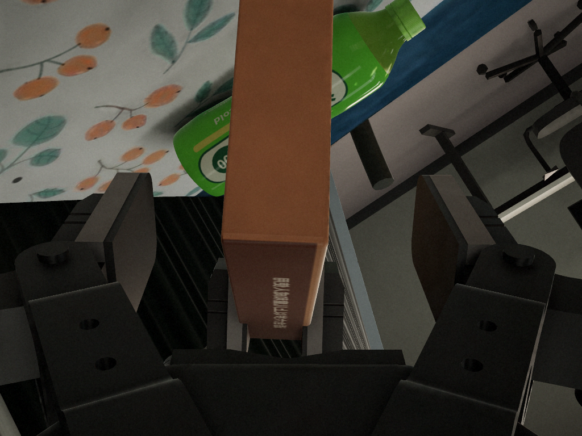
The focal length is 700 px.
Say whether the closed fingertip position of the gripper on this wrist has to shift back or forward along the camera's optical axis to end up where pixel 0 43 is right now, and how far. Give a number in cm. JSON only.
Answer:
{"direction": "forward", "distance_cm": 19.7}

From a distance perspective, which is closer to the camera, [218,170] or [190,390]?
[190,390]

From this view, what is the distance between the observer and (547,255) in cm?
11.6

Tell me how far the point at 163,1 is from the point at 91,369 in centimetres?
34.7

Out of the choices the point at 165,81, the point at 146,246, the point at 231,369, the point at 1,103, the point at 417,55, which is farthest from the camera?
the point at 417,55

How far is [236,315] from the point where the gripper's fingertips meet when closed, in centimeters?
7.9

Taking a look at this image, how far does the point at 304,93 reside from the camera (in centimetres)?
16.6

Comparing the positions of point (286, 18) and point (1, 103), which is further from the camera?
point (1, 103)

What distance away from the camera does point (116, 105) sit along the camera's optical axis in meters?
0.48

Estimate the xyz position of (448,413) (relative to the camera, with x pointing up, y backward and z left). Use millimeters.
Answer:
(-19, -69, -16)

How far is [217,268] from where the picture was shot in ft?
0.76

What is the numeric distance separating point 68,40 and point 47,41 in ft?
0.04

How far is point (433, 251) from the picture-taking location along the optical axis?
0.14 m

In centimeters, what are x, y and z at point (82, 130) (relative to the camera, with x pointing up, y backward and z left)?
(6.1, -48.4, 14.5)

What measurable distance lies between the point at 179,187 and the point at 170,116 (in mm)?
166

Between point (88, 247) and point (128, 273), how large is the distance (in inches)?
0.72

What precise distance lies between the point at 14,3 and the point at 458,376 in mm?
320

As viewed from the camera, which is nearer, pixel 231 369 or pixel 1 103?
pixel 231 369

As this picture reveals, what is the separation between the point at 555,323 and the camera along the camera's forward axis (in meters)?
0.11

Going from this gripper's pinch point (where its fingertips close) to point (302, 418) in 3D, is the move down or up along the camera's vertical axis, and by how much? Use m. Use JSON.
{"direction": "down", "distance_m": 0.024}

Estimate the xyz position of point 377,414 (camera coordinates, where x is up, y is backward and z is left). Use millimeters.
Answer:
(-23, -81, -10)

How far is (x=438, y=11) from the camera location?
63.2 cm

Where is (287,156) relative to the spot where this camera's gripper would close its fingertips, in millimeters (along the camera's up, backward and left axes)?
(14, -2, -1)

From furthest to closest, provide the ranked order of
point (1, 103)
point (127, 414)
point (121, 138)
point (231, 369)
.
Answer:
point (121, 138) → point (1, 103) → point (231, 369) → point (127, 414)

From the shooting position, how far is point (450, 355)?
8.2 cm

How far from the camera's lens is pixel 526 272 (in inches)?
4.36
